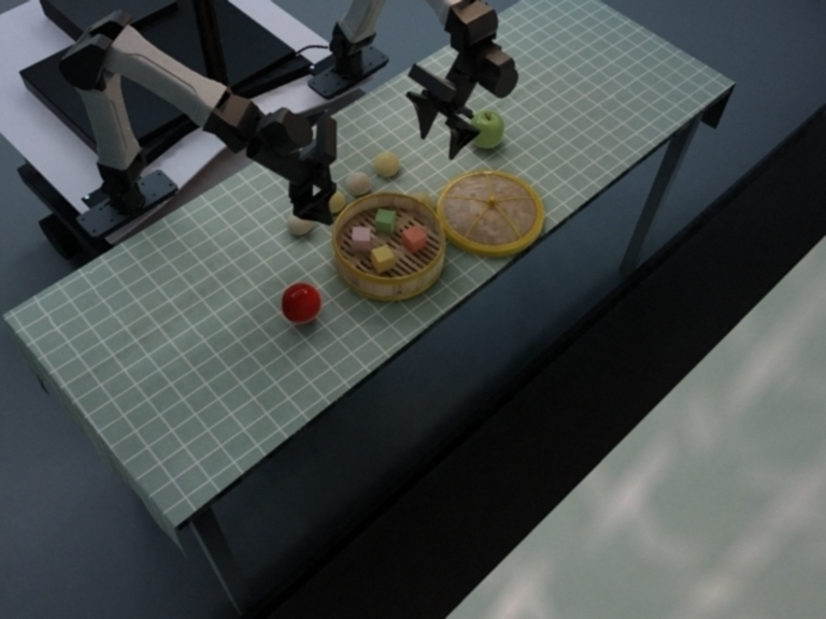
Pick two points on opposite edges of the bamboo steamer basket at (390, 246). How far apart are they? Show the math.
Real size ≈ 21.3 cm
Edges: (332, 246), (444, 246)
Size in the image = 444 − 332 = 112 px
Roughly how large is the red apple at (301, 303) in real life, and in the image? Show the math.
Real size ≈ 7.4 cm
Edges: (301, 282), (301, 323)
Size in the image = 323 − 282 = 41 px
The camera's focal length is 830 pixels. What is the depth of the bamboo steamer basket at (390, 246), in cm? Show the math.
Distance = focal length × real size / size in the image = 830 × 21.3 / 112 = 157.8 cm
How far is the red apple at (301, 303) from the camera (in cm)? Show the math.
Distance = focal length × real size / size in the image = 830 × 7.4 / 41 = 149.8 cm
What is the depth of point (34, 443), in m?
2.20
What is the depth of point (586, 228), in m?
2.68
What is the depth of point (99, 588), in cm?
199.4
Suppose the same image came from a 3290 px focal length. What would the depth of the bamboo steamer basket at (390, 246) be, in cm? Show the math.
Distance = focal length × real size / size in the image = 3290 × 21.3 / 112 = 625.7 cm
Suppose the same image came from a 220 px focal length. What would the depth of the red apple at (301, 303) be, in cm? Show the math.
Distance = focal length × real size / size in the image = 220 × 7.4 / 41 = 39.7 cm
